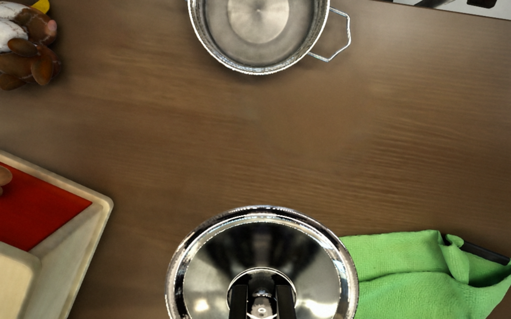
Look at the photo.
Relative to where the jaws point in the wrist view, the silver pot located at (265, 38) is 143 millimeters up.
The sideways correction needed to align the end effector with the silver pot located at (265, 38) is 5 millimeters to the right.
